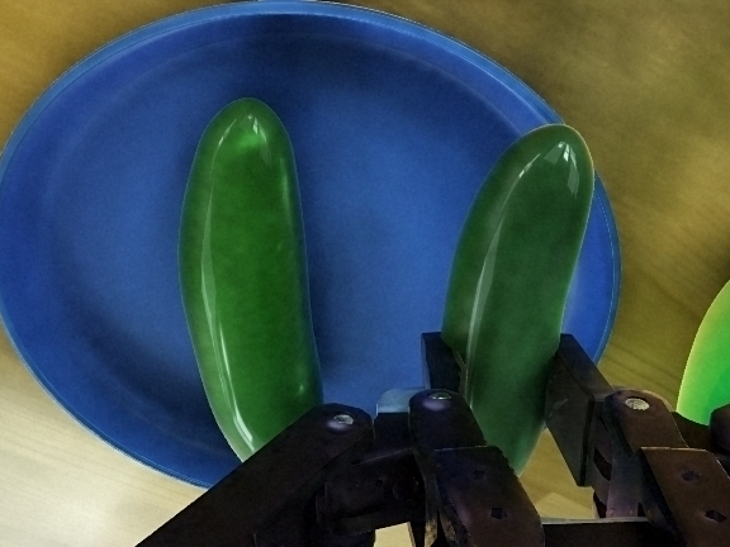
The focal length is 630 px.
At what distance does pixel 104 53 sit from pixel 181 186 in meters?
0.048

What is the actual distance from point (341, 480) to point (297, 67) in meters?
0.105

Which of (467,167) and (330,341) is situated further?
(330,341)

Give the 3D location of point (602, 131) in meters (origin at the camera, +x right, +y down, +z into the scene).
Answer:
(0.067, -0.040, 0.178)

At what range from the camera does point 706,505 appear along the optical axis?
0.085 m

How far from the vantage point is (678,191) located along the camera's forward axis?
0.189 meters

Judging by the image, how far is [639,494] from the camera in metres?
0.096

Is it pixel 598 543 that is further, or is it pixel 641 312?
pixel 641 312

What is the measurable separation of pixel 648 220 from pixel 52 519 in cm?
28.1

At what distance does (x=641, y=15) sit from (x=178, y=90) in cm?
12.2

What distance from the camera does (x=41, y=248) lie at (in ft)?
0.646

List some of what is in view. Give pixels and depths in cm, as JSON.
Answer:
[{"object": "green vegetable", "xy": [245, 176], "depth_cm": 15.0}]

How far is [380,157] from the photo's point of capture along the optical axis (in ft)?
0.591

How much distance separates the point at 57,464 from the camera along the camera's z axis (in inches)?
10.57

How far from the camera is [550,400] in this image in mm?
150

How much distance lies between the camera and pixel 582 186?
4.85 inches

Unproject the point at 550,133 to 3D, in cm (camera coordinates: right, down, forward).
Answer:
(3.6, -2.7, 12.2)

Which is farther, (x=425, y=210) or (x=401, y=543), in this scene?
(x=401, y=543)
